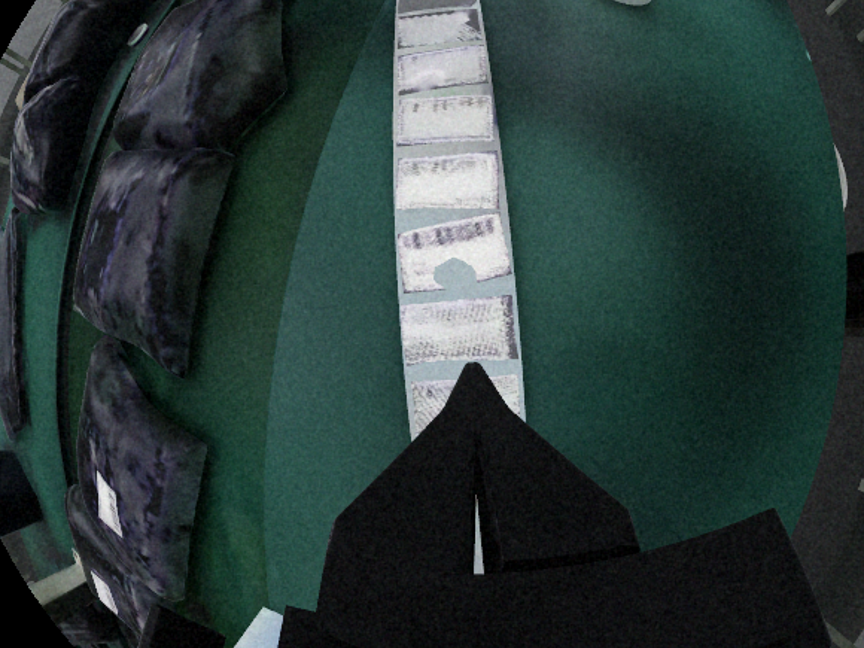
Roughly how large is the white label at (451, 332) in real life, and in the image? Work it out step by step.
Physical size ~ 5.8 cm
Endpoints: (402, 337), (513, 326)
Apparent size = sqrt((513 - 402)**2 + (337 - 326)**2) = 112 px
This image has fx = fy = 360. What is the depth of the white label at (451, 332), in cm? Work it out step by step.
Distance = focal length * physical size / apparent size = 360 * 5.8 / 112 = 18.6 cm
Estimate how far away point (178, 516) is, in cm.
18.1
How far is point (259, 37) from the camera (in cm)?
20.0
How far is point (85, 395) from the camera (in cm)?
17.1
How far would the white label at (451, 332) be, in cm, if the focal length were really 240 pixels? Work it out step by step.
Distance = focal length * physical size / apparent size = 240 * 5.8 / 112 = 12.4 cm
